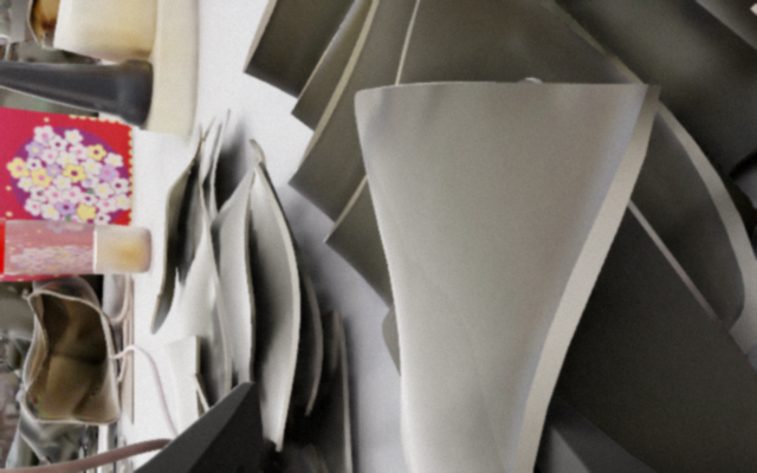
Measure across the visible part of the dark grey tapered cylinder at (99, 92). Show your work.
Real span ≈ 11.6 cm
Edges: (21, 92), (152, 92)
Apparent span = 152 - 21 = 131 px
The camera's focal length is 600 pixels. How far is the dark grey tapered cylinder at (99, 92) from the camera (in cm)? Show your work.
Distance = focal length × real span / apparent span = 600 × 11.6 / 131 = 53.1 cm
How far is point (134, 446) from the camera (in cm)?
35.4
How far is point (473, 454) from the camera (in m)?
0.108
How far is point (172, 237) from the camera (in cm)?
48.2
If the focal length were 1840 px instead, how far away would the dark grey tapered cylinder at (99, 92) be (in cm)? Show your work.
Distance = focal length × real span / apparent span = 1840 × 11.6 / 131 = 162.9 cm
